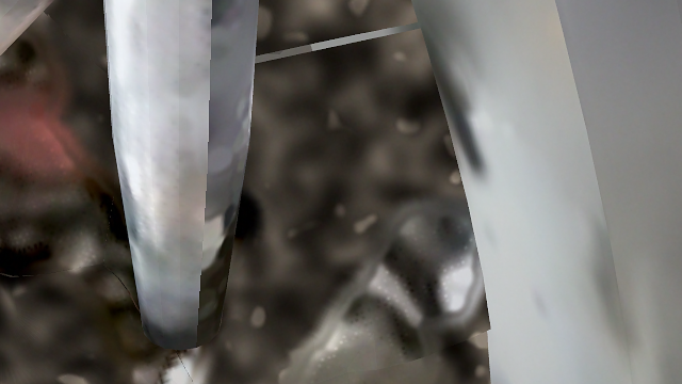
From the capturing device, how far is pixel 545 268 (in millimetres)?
100

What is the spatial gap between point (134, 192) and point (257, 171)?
0.084ft

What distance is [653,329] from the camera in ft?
0.28

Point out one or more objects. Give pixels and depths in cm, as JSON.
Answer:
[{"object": "long silver rod", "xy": [171, 139], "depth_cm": 9.1}]

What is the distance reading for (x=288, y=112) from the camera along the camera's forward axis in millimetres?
116

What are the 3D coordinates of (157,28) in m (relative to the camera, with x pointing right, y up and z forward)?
(-0.021, 0.018, 0.084)

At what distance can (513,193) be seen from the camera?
0.337ft

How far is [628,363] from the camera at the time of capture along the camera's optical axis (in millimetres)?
85

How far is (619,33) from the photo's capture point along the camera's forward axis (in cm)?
7.7

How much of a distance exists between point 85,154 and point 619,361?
0.268 feet

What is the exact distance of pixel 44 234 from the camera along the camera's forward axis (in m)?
0.12

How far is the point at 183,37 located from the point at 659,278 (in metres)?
0.06

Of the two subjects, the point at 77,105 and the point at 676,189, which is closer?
the point at 676,189

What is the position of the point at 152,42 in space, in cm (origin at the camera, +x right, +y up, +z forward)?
(-2.1, 1.7, 8.5)

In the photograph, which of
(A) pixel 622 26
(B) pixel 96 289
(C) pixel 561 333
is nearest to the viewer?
(A) pixel 622 26

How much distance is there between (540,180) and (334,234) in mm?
37

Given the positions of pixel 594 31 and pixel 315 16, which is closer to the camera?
pixel 594 31

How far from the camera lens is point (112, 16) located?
0.284 feet
